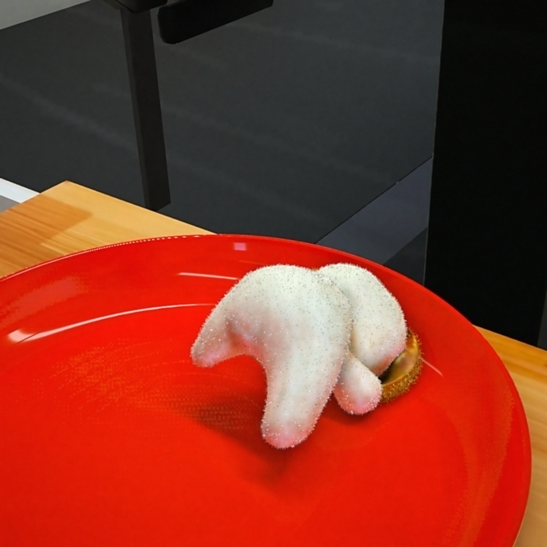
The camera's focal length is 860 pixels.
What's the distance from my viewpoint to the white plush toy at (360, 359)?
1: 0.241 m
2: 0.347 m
1
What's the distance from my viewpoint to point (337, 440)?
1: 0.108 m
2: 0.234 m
2
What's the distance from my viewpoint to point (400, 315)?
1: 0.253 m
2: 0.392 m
1
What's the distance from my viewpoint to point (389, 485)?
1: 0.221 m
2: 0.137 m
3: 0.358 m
1
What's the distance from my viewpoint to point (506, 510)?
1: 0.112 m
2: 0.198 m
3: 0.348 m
2
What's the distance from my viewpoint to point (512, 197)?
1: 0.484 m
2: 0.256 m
1
